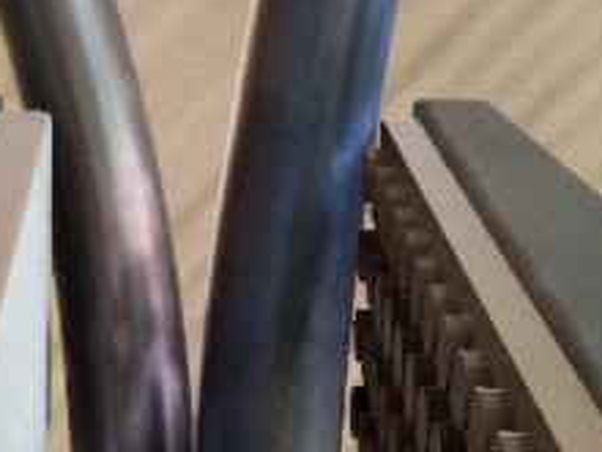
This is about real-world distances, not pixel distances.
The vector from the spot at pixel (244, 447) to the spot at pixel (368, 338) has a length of 0.009 meters.
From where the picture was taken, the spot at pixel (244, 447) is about 0.096 meters away.
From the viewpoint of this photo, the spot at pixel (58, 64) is 0.098 meters away.
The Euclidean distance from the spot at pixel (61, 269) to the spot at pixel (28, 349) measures 0.017 meters.
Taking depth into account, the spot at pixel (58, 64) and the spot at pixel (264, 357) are 0.020 meters apart.
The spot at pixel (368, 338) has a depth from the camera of 0.097 meters.
